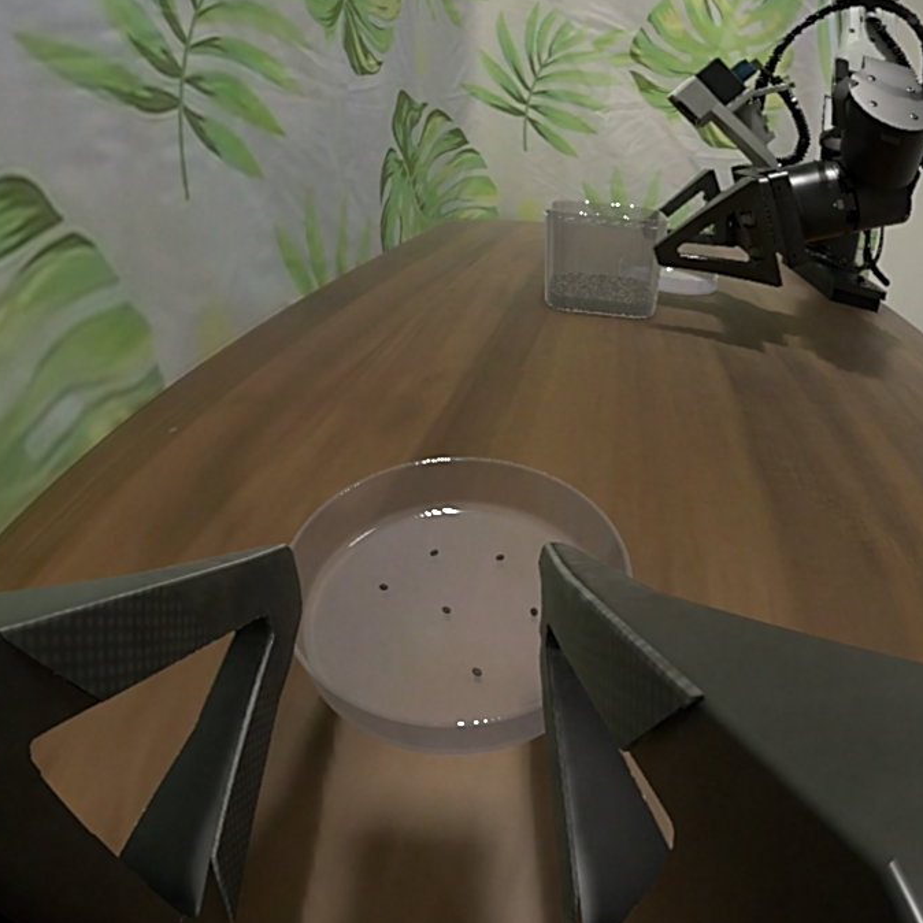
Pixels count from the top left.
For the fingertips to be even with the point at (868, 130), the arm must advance 7 inches.
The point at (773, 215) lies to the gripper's right.
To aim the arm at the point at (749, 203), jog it 6 inches right and 4 inches up.
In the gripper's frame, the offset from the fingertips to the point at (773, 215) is 7 inches right, 4 inches up and 8 inches forward.
